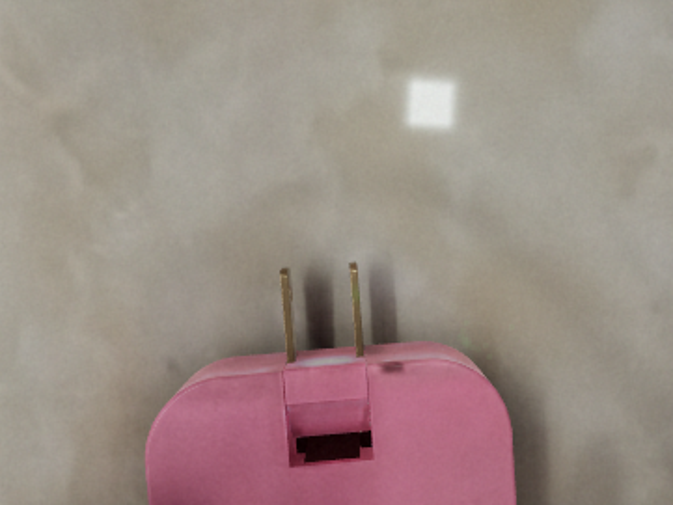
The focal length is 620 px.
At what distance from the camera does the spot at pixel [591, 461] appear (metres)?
0.127 metres
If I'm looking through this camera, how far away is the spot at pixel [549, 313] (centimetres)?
12.5 centimetres
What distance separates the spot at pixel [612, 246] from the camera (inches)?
4.9 inches
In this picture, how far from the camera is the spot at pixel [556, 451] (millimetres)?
127 millimetres
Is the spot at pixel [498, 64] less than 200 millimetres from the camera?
yes
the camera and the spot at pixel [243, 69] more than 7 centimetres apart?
yes
